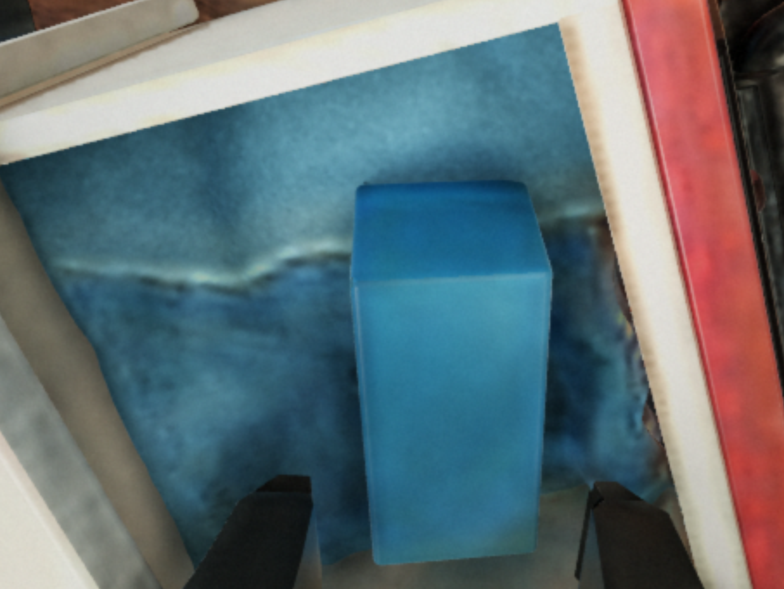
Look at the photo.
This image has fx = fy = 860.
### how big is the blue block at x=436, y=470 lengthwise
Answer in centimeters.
6

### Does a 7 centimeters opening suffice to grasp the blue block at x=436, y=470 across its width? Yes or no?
yes

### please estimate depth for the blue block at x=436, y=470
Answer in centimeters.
14

